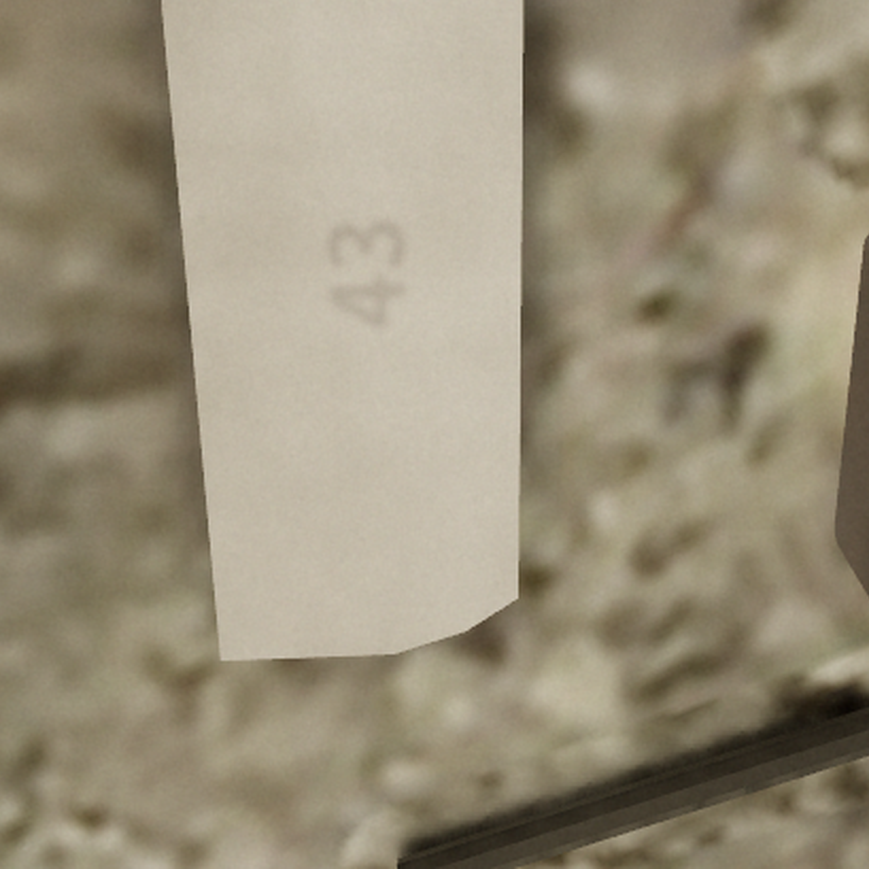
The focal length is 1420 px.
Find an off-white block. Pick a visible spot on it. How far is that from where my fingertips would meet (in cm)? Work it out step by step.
Where the fingertips would meet: at (393, 407), depth ≈ 7.5 cm
Off-white block: at (364, 185), depth ≈ 10.2 cm
Forward = object depth - fingertip depth = 10.2 - 7.5 = 2.7 cm
Right of the fingertips ≈ -0.2 cm
Down from the fingertips ≈ -1.5 cm
Total distance = sqrt(forward^2 + right^2 + down^2) = sqrt(2.7^2 + (-0.2)^2 + (-1.5)^2) = 3.1 cm
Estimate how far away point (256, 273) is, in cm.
10.4
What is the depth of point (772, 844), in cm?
15.0
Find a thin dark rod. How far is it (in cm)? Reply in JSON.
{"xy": [819, 738], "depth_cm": 14.0}
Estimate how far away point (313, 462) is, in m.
0.110
